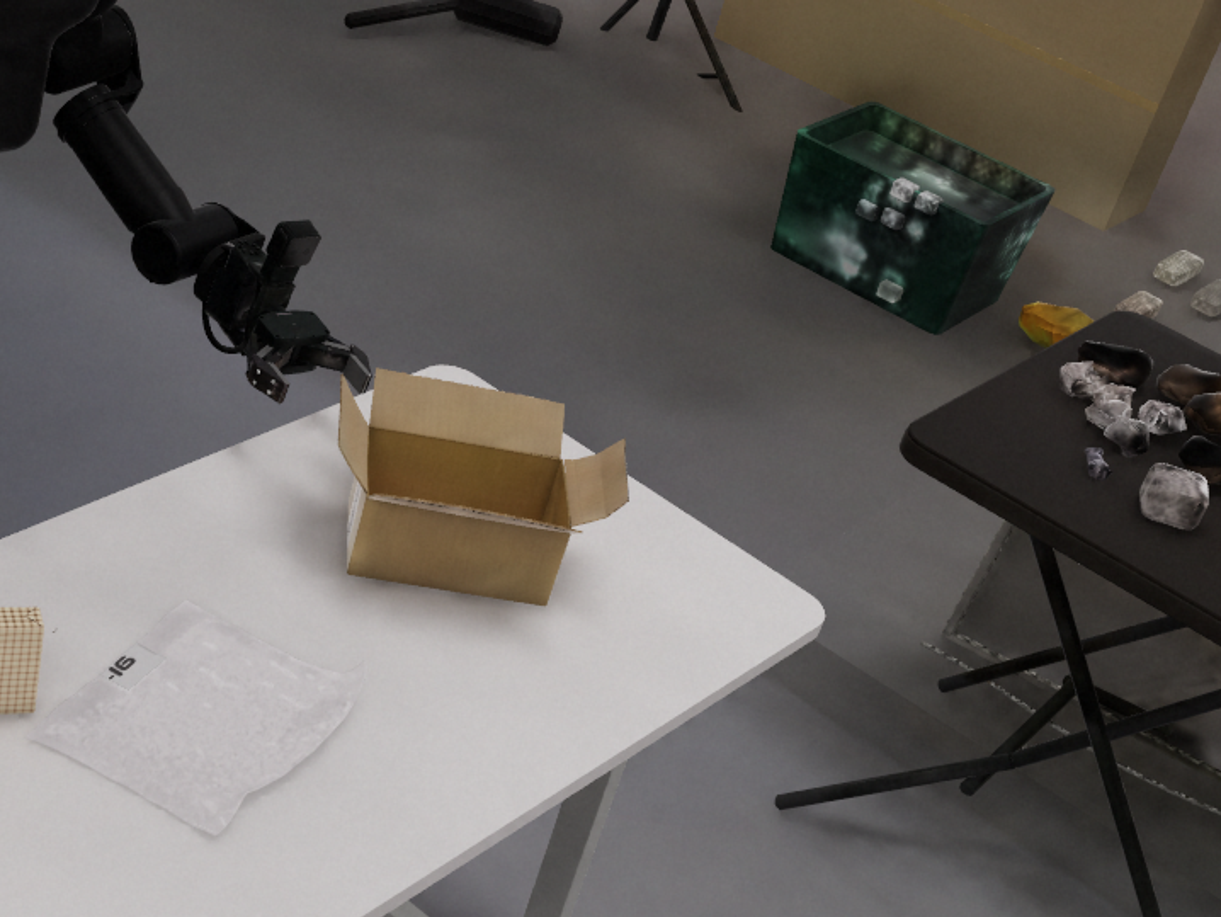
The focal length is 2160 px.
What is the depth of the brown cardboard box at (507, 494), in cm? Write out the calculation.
Real size ≈ 27.9 cm
Edge pixels: (350, 469), (614, 512)
Size in the image = sqrt((614 - 350)^2 + (512 - 469)^2) = 267 px
Depth = focal length * real size / size in the image = 2160 * 27.9 / 267 = 225.7 cm
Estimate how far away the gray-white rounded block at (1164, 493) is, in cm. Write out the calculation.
Real size ≈ 9.0 cm
Edge pixels: (1141, 486), (1207, 506)
Size in the image = sqrt((1207 - 1141)^2 + (506 - 486)^2) = 69 px
Depth = focal length * real size / size in the image = 2160 * 9.0 / 69 = 281.7 cm
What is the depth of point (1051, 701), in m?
3.477
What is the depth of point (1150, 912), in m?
3.064
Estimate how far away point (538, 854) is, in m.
3.205
